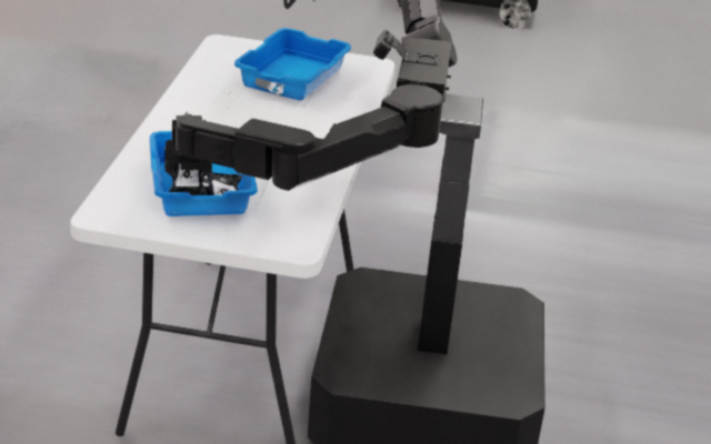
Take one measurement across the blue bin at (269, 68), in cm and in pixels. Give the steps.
Physical span ≈ 26.4 cm
Edges: (245, 52), (334, 74)
Span in pixels = √((334 − 245)² + (74 − 52)²) = 92 px
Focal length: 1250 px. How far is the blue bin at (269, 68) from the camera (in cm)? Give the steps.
Distance from the camera = focal length × physical span / span in pixels = 1250 × 26.4 / 92 = 358.7 cm
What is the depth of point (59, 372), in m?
3.56
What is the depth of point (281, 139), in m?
2.61
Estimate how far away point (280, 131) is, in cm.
264.1
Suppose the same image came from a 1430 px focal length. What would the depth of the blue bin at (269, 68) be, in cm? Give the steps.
Distance from the camera = focal length × physical span / span in pixels = 1430 × 26.4 / 92 = 410.3 cm
